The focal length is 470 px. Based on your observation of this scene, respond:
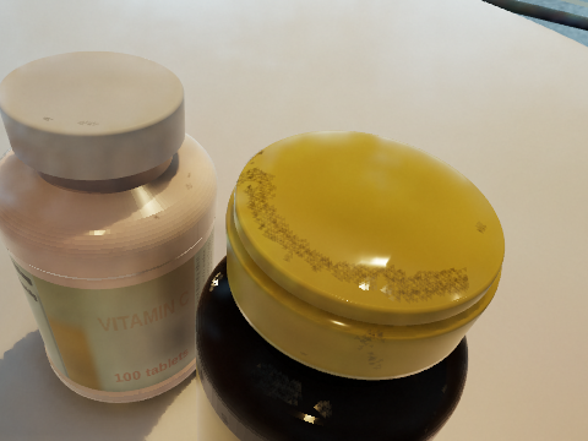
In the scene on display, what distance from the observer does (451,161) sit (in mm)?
283

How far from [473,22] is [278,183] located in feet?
1.689

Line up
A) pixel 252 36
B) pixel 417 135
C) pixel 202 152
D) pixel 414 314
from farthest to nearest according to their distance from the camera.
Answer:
pixel 252 36 > pixel 417 135 > pixel 202 152 > pixel 414 314

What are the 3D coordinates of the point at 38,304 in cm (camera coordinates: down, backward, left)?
(2.1, -11.8, 6.5)

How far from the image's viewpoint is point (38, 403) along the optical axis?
5.69 inches

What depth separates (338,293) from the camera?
0.175ft

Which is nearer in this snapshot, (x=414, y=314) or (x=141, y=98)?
(x=414, y=314)

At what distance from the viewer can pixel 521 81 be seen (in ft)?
1.284

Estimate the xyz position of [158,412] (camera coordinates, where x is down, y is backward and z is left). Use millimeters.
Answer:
(61, -148, 43)

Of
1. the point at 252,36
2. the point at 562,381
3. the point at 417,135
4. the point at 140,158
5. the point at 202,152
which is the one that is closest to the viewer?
the point at 140,158

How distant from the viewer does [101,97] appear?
0.100 m

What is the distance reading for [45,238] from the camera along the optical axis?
99 millimetres

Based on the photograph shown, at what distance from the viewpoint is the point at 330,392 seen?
69 mm

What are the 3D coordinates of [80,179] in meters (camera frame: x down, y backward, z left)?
(-0.009, -0.096, 0.044)

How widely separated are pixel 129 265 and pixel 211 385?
0.043 metres

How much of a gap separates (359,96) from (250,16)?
0.156m

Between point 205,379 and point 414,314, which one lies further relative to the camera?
point 205,379

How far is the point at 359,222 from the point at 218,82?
11.08 inches

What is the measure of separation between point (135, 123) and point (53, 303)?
0.170 ft

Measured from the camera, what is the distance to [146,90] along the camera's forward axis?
4.13 inches

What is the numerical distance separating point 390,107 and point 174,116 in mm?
248

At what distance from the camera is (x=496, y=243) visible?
6.3 cm

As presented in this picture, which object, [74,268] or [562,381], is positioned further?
[562,381]
